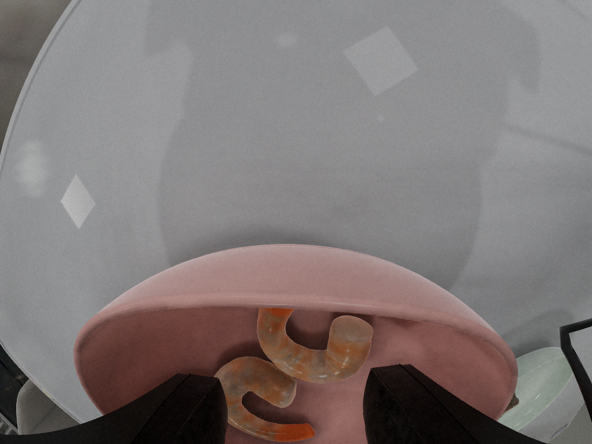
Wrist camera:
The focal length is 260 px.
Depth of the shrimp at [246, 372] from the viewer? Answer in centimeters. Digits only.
9.2

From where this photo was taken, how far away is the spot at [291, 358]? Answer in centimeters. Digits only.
8.9

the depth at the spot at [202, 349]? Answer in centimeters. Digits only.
9.7

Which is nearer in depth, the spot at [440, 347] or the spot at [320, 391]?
spot at [440, 347]

